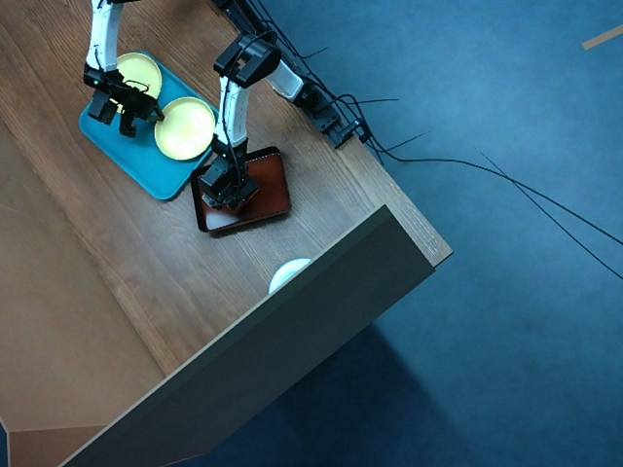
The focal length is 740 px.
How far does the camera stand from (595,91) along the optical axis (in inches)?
100.77

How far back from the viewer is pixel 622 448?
2341 millimetres

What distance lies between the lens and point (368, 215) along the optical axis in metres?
1.138

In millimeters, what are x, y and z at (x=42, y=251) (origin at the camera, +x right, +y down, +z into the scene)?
(-688, 46, 1894)

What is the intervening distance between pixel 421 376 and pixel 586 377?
535 millimetres

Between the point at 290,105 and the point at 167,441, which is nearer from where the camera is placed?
the point at 167,441

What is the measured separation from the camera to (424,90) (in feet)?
8.923

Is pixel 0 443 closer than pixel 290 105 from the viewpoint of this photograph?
No

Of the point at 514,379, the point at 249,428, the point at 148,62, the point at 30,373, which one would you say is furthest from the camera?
the point at 249,428

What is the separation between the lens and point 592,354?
7.915ft

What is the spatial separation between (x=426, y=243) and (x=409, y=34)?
1182 mm

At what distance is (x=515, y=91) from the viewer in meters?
2.632

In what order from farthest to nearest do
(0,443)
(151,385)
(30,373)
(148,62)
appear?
(0,443) → (148,62) → (151,385) → (30,373)

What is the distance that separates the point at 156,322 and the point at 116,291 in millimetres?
155

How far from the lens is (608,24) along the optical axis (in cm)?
258.9

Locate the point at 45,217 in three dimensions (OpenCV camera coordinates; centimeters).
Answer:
(-74.1, -4.5, 206.3)

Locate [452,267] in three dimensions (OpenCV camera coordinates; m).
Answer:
(0.489, 0.117, 2.580)

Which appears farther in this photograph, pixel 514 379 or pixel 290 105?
pixel 514 379

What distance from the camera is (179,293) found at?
6.675ft

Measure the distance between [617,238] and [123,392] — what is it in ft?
5.453

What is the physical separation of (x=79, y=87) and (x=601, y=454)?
1988mm

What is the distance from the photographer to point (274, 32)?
160.2 cm

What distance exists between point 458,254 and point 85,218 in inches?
49.29
